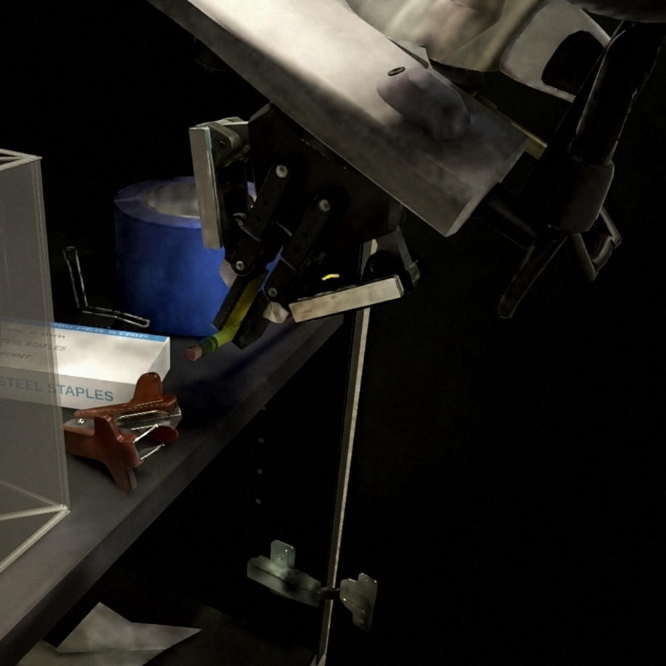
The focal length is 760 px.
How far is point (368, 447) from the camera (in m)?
0.590
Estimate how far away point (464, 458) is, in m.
0.537
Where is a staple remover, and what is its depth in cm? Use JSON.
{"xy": [91, 432], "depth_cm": 34.4}
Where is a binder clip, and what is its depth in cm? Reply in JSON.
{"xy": [98, 318], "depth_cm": 46.2}
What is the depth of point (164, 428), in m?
0.368
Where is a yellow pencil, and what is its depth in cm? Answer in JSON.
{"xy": [189, 354], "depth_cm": 36.7}
